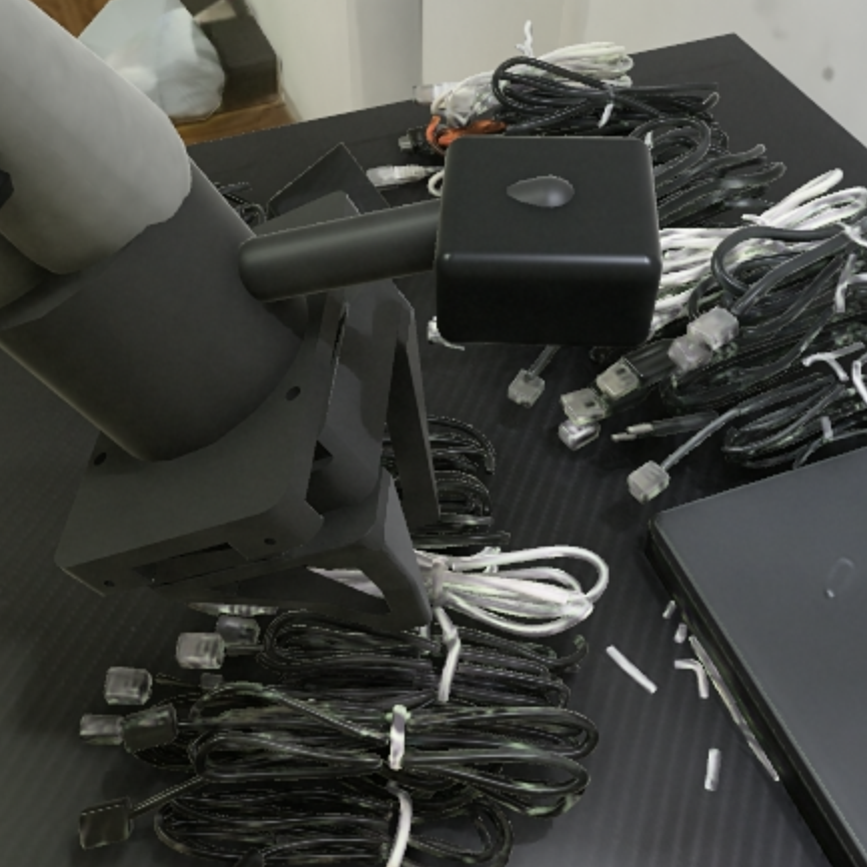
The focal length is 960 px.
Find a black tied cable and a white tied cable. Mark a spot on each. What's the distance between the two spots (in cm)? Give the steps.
Black tied cable: pixel (343, 829), depth ≈ 28.1 cm
White tied cable: pixel (517, 597), depth ≈ 29.8 cm
Difference in the image plane ≈ 8.4 cm
Depth difference = 29.8 - 28.1 = 1.7 cm
Straight-line distance = √(difference in the image plane² + depth difference²) = √(8.4² + 1.7²) = 8.6 cm
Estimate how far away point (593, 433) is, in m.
0.363
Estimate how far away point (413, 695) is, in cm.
28.4
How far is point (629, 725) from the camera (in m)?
0.309
